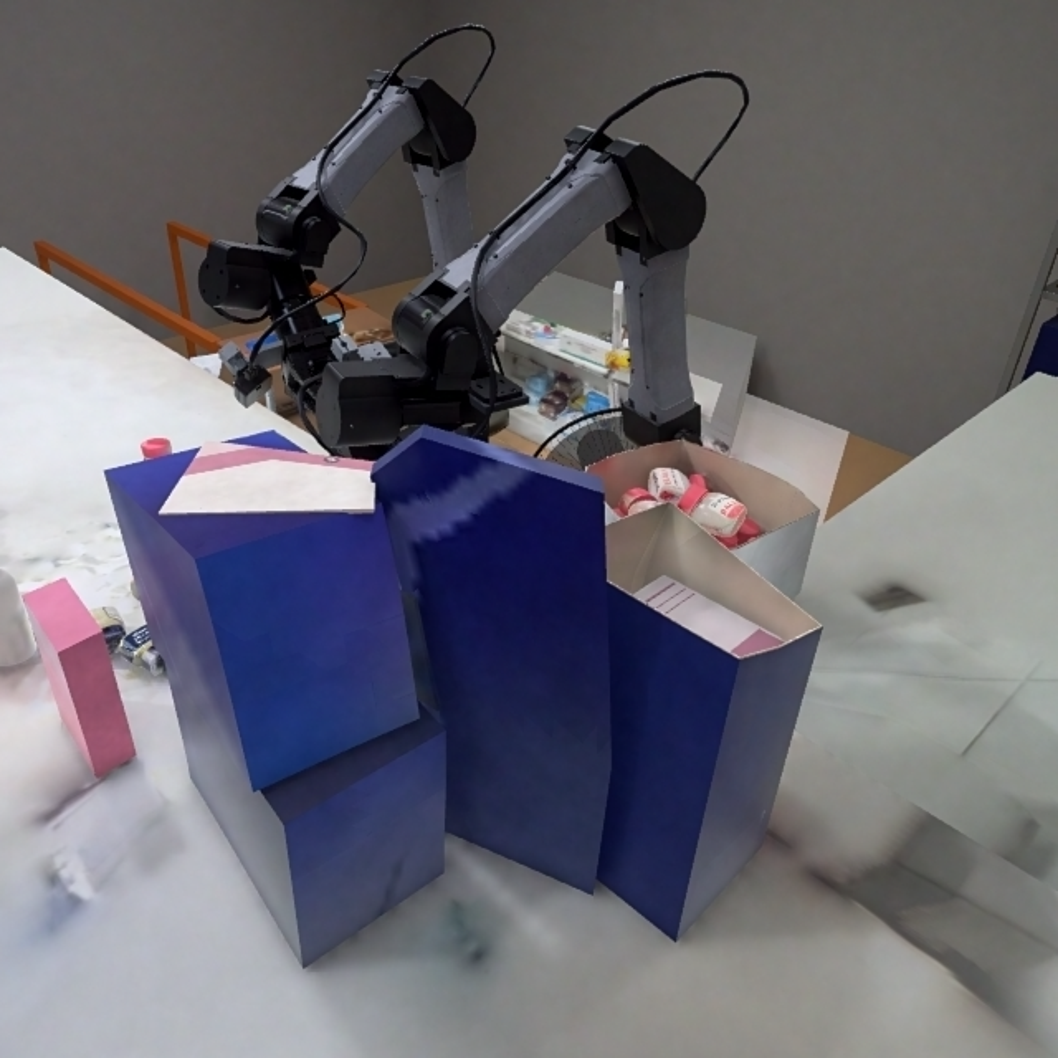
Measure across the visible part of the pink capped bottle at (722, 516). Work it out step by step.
True size ≈ 4.0 cm
Opposite edges: (697, 504), (740, 525)
Size in the image = √((740 − 697)² + (525 − 504)²) = 48 px
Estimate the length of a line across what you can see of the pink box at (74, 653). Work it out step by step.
True size ≈ 16.2 cm
Opposite edges: (52, 582), (111, 770)
Size in the image = √((111 − 52)² + (770 − 582)²) = 197 px
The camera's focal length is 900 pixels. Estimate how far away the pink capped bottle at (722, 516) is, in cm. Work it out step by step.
Depth = focal length × true size / size in the image = 900 × 4.0 / 48 = 75.0 cm
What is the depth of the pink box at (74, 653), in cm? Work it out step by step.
Depth = focal length × true size / size in the image = 900 × 16.2 / 197 = 74.0 cm
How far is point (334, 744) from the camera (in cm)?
57.6
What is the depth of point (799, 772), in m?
0.780
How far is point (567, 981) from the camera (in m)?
0.613
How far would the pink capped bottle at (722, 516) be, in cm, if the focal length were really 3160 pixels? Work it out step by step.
Depth = focal length × true size / size in the image = 3160 × 4.0 / 48 = 263.3 cm
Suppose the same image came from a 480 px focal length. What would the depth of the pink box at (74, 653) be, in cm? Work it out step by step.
Depth = focal length × true size / size in the image = 480 × 16.2 / 197 = 39.5 cm
